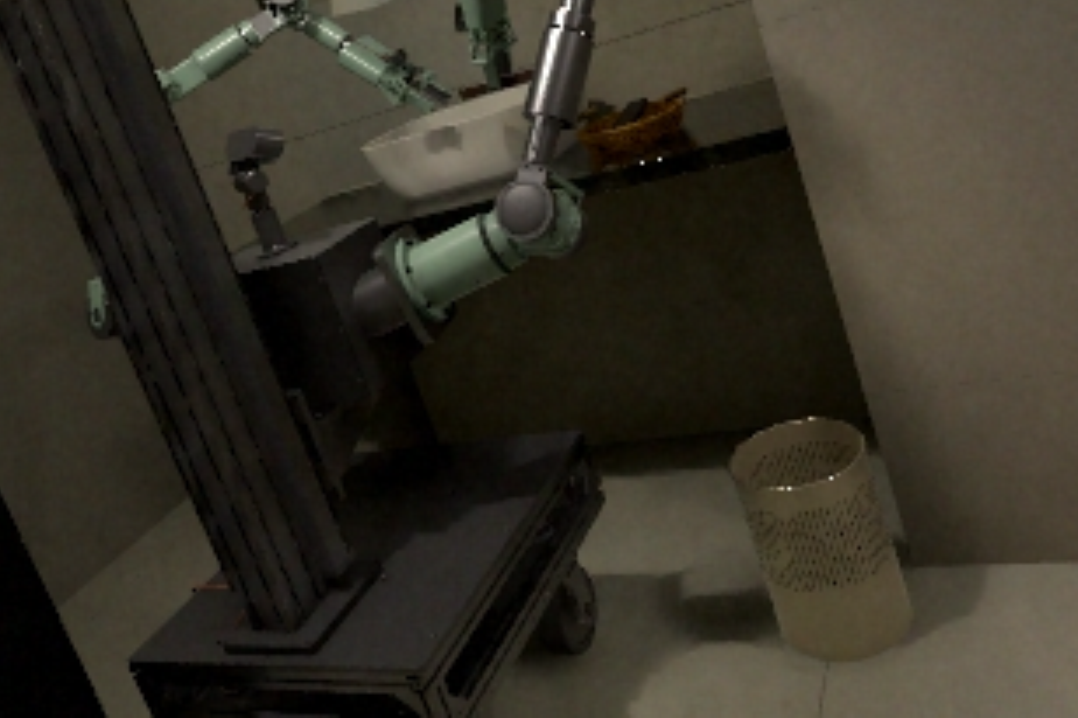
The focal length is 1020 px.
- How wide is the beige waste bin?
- around 0.19 meters
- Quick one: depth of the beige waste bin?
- around 1.50 meters
